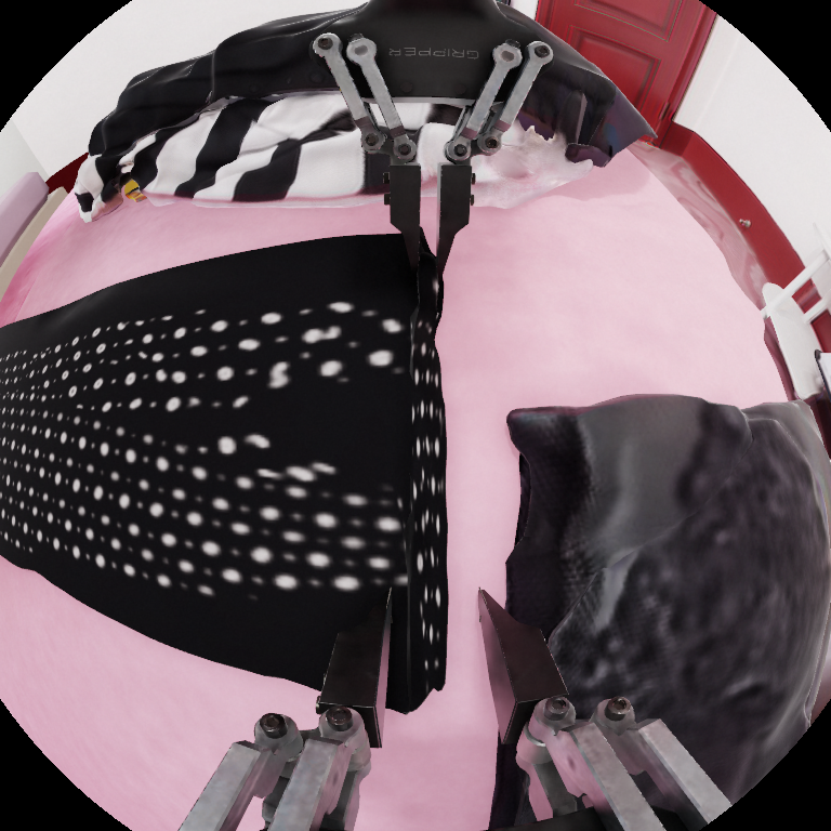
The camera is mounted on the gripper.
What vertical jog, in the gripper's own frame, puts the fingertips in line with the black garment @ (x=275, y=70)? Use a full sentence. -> The TCP, moving up or down in the tool frame to center on the black garment @ (x=275, y=70), needs to go 12.7 inches up.
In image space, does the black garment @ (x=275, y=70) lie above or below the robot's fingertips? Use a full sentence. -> In the image, the black garment @ (x=275, y=70) is above the robot's fingertips.
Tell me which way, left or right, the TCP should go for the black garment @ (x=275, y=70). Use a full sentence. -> In this image, the black garment @ (x=275, y=70) sits on the gripper's left.
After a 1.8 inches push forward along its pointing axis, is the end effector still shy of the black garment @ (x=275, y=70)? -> yes
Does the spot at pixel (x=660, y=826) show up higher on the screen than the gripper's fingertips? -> No.
